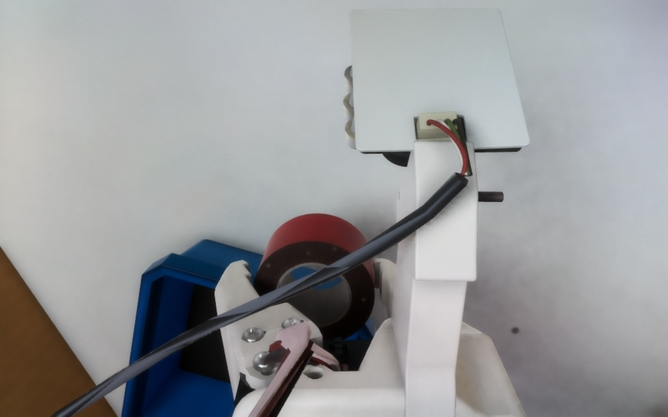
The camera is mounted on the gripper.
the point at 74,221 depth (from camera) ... 28.9 cm
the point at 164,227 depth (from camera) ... 28.6 cm
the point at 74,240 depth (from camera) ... 29.3 cm
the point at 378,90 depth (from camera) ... 9.8 cm
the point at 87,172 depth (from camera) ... 27.9 cm
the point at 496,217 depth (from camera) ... 26.8 cm
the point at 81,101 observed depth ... 26.5 cm
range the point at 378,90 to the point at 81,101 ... 22.2 cm
